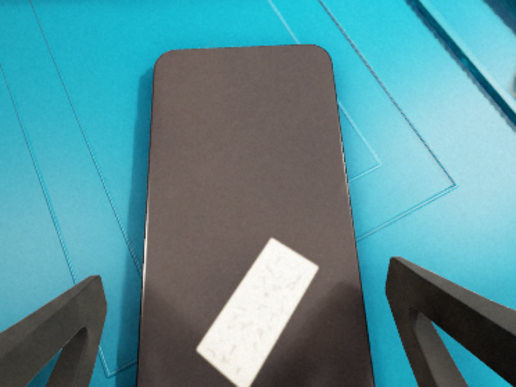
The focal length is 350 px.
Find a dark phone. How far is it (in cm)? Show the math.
Location: (211, 315)
Endpoints: (141, 268), (360, 268)
Size in the image = 360 − 141 = 219 px
Physical size ≈ 7.5 cm
Distance = focal length × physical size / size in the image = 350 × 7.5 / 219 = 12.0 cm
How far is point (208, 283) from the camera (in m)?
0.120
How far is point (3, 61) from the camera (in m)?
0.162
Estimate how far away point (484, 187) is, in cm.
13.9
